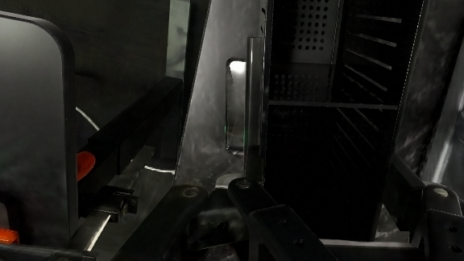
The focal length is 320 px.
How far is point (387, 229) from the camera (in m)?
0.33
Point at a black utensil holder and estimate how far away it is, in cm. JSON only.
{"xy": [312, 26], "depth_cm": 21.8}
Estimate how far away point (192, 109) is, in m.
0.27
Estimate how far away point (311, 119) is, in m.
0.24
